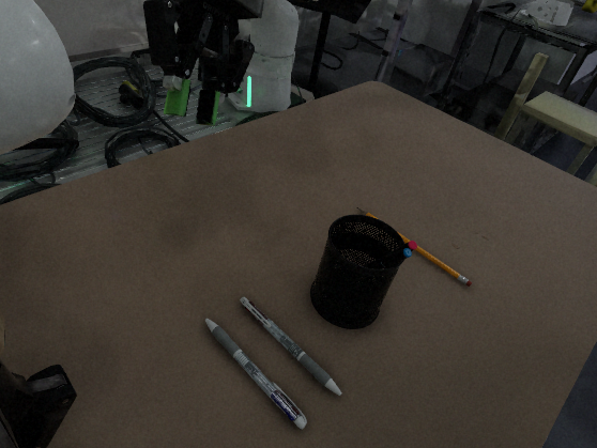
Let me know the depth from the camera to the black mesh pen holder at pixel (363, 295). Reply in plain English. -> Roughly 477 mm from the viewpoint.
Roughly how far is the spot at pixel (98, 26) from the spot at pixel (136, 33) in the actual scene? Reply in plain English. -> Around 114 mm, point to point.
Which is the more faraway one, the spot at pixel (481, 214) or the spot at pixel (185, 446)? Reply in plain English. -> It's the spot at pixel (481, 214).
